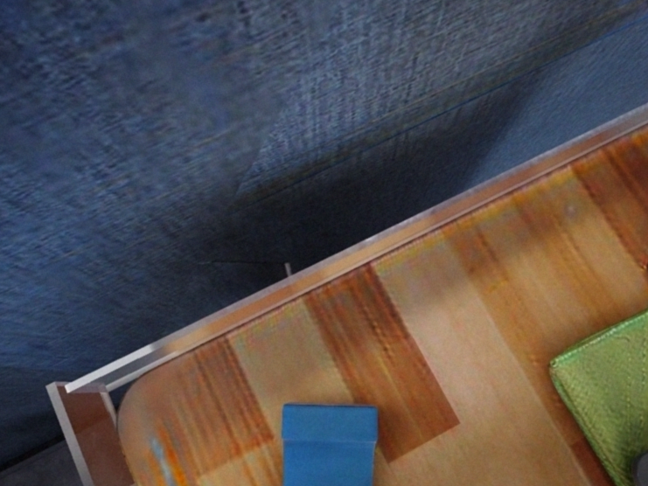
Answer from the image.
range to the spot at pixel (38, 458) (millimetres):
704
range to the spot at pixel (317, 184) (millimetres):
295
range to the spot at pixel (104, 137) (millimetres):
165
range to the spot at pixel (156, 430) (millimetres):
191
range to the spot at pixel (139, 59) (millimetres):
142
range to the spot at pixel (563, 426) (millimetres):
192
measured depth of the spot at pixel (177, 172) (millimetres):
208
